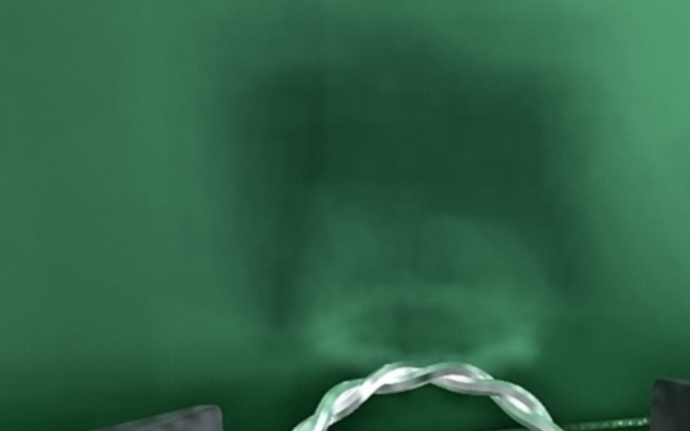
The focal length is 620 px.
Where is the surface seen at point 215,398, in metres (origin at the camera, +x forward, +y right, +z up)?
(0.104, -0.020, -0.029)

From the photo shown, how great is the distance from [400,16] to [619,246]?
0.047 m

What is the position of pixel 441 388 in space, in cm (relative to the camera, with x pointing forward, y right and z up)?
(10.0, 1.6, -2.8)

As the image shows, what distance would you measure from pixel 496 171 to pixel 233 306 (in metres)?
0.045

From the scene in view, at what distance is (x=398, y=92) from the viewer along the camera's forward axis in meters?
0.085

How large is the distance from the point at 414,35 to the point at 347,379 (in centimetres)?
5.4

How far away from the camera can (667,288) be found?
0.091m

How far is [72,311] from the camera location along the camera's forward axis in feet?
0.332

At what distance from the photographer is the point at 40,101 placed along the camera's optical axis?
91 millimetres

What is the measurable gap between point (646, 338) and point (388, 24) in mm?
63

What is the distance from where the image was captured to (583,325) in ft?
0.310

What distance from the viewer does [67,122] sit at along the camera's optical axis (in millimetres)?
91

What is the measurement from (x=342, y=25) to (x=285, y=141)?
0.059 ft

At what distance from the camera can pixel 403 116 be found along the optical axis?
0.086 meters

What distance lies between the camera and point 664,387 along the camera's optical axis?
7.2cm

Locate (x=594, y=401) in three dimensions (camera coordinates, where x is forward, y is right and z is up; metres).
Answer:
(0.099, 0.041, -0.031)

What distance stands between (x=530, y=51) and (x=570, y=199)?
0.89 inches

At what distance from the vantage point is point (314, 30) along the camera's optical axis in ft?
0.275
